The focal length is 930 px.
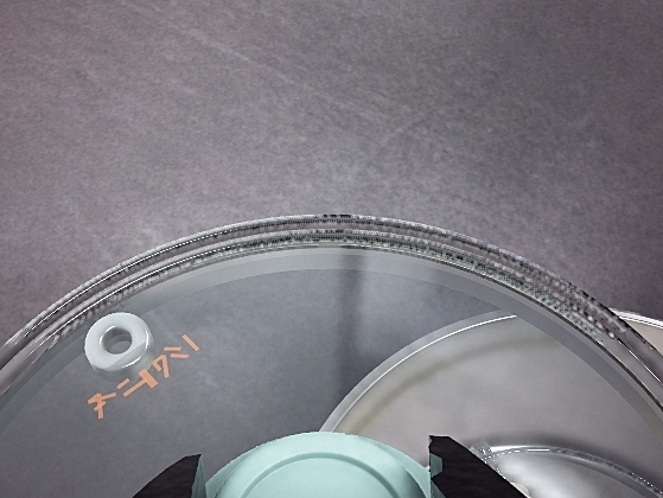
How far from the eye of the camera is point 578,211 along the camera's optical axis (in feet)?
1.26

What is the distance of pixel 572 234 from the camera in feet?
1.24

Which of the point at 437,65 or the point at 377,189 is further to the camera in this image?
the point at 437,65

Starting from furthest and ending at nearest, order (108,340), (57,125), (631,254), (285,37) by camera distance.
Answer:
(285,37), (57,125), (631,254), (108,340)

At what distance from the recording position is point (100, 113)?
0.42m

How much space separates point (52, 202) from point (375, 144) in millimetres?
138

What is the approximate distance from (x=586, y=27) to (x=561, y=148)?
0.08 meters

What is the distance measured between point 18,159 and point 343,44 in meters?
0.15

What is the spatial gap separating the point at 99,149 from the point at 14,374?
242 millimetres

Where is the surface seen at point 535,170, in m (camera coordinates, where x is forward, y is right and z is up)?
(0.397, 0.086, 0.033)

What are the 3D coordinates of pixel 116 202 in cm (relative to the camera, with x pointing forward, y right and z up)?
(39.0, -8.9, 1.9)

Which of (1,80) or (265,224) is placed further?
(1,80)

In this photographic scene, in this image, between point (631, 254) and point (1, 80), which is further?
point (1, 80)

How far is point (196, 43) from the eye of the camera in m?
0.44

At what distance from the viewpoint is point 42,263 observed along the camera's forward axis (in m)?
0.37

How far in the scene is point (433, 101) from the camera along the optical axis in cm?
41.9

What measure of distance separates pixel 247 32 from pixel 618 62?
0.565 feet

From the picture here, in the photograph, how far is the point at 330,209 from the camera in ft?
1.27

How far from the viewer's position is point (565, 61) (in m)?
0.43

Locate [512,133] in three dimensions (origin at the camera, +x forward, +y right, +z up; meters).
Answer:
(0.409, 0.079, 0.050)

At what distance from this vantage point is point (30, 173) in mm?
398

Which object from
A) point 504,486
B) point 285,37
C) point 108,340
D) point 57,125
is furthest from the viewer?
point 285,37

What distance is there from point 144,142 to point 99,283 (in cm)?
23.1
